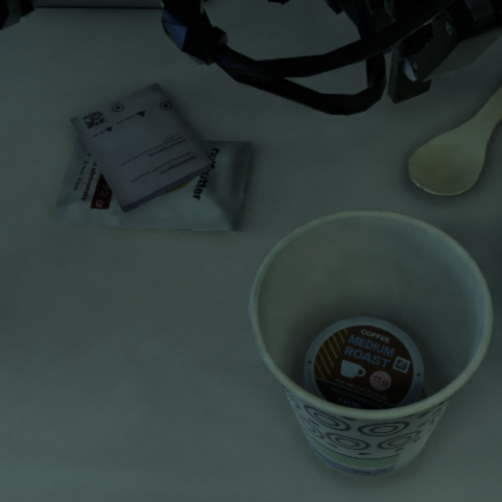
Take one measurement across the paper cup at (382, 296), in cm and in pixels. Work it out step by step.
True span: about 9.3 cm
Opposite edges: (298, 419), (432, 224)
Span in pixels = sqrt((432 - 298)^2 + (419 - 224)^2) = 237 px
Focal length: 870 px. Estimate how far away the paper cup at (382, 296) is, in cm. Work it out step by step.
Distance from the camera = focal length * true span / span in pixels = 870 * 9.3 / 237 = 34.1 cm
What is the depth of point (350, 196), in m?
0.48
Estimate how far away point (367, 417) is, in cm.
30.0
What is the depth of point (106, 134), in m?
0.52
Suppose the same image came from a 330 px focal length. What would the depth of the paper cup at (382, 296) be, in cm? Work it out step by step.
Distance from the camera = focal length * true span / span in pixels = 330 * 9.3 / 237 = 12.9 cm
